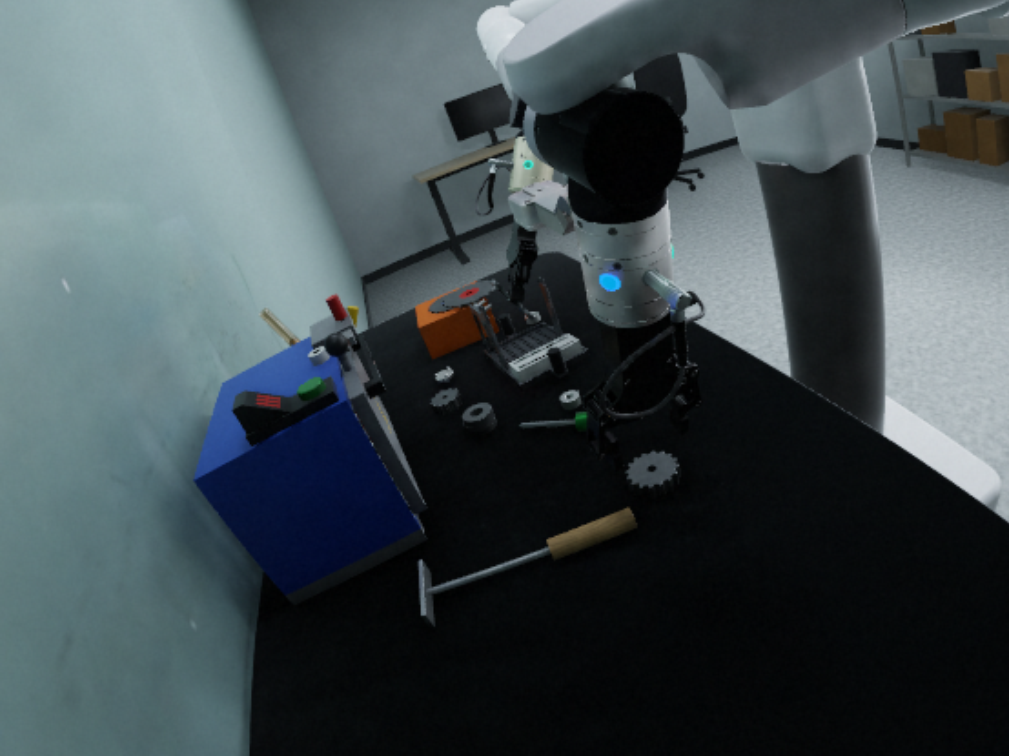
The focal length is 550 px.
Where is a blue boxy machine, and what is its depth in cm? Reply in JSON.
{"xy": [288, 449], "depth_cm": 42.5}
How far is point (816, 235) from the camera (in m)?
0.64
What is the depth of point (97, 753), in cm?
20.7
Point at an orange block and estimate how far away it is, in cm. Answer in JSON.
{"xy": [443, 341], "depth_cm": 85.4}
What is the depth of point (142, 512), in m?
0.39
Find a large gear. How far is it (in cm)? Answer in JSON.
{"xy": [656, 481], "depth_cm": 45.0}
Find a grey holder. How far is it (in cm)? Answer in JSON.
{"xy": [525, 357], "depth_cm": 70.9}
